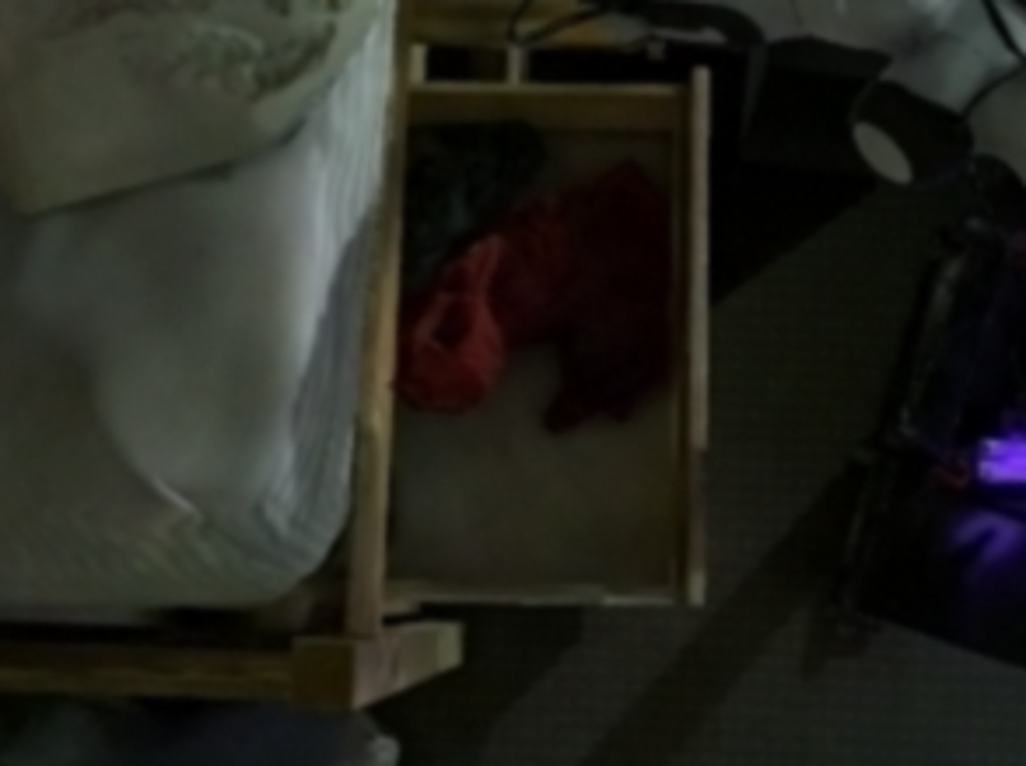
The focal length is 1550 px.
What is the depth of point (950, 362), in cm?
171.7
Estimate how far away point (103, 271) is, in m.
1.291
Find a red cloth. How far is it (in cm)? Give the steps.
Position in the image: (618, 320)
Endpoints: (410, 297), (671, 297)
Apparent size = 671 − 410 = 261 px
True size ≈ 31.7 cm
Depth = focal length × true size / apparent size = 1550 × 31.7 / 261 = 188.3 cm
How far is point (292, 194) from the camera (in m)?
1.327
